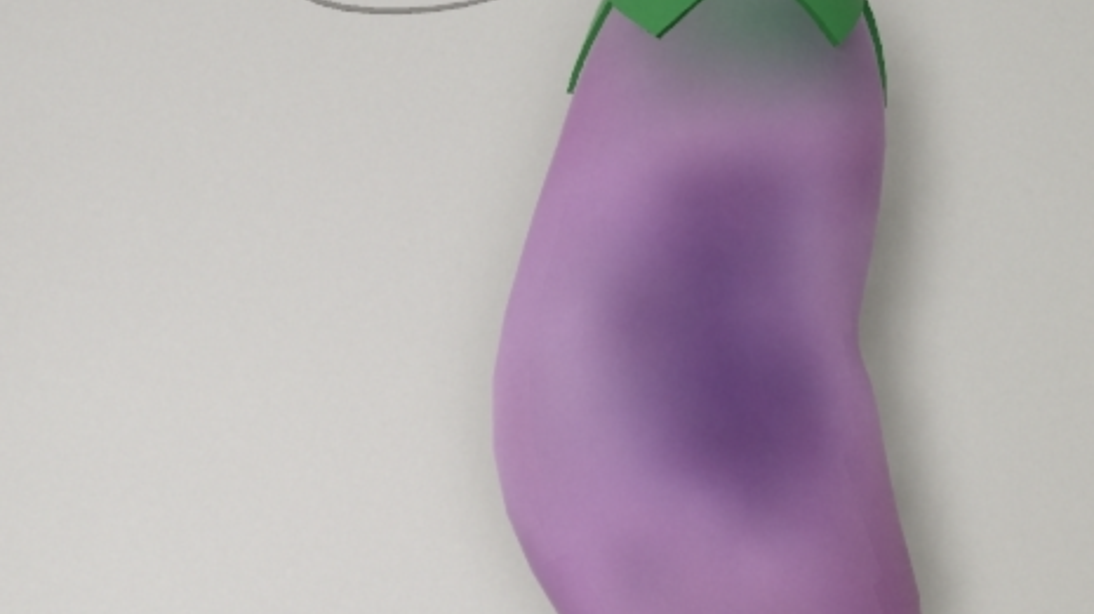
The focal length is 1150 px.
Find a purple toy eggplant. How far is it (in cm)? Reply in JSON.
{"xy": [732, 194], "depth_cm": 11.4}
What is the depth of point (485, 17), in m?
0.150
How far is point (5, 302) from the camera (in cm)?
15.3
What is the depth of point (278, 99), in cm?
15.2
